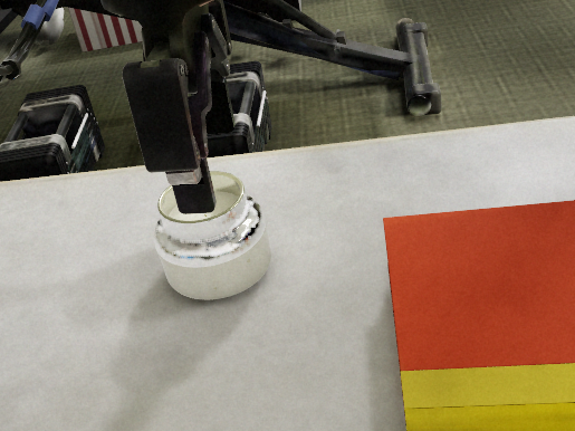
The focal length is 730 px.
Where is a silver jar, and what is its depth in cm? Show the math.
Position in the image: (209, 268)
Opposite edges: (158, 256), (265, 217)
Size in pixels = sqrt((265 - 158)^2 + (256 - 217)^2) = 114 px
Actual size ≈ 7.8 cm
Depth = focal length * actual size / size in pixels = 730 * 7.8 / 114 = 49.9 cm
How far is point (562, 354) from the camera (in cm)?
35.5
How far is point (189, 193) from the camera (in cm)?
41.4
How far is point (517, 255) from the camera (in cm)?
41.7
